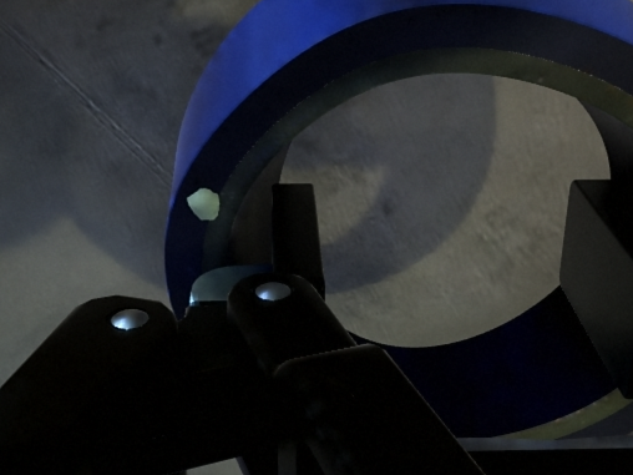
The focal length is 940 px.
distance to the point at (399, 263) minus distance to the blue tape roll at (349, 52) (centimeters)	10.3
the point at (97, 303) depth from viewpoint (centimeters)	11.9
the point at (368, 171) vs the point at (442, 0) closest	point at (442, 0)
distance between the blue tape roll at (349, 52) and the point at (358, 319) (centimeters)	11.9
